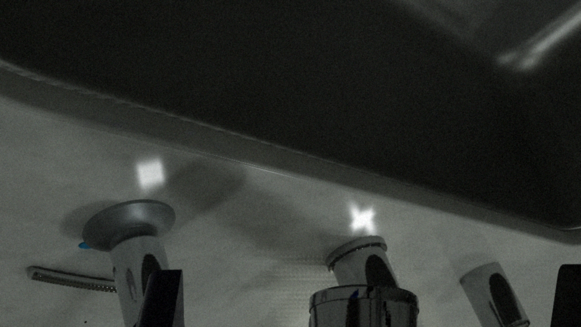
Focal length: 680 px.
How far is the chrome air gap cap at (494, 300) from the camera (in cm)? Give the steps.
Real size ≈ 4.3 cm
Endpoints: (474, 311), (514, 291)
Size in the image = √((514 - 474)² + (311 - 291)²) = 45 px
Distance from the camera = focal length · real size / size in the image = 680 · 4.3 / 45 = 65.0 cm
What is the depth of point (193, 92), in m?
0.368
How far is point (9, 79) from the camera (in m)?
0.280
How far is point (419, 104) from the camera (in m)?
0.607
